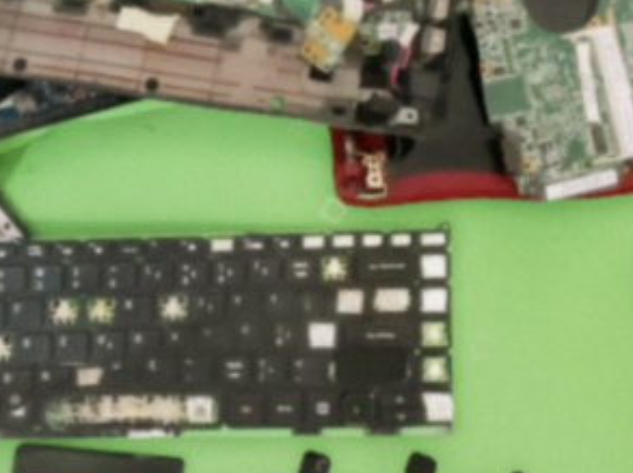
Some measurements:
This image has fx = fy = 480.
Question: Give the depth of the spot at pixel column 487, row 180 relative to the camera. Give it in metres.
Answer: 0.266

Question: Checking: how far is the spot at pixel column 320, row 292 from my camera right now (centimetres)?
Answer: 27.9

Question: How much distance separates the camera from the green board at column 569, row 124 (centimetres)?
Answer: 25.1

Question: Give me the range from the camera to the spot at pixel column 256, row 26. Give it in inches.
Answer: 9.0

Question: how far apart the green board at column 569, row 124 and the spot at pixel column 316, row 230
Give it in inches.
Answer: 6.0

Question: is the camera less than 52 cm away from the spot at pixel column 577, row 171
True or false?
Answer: true

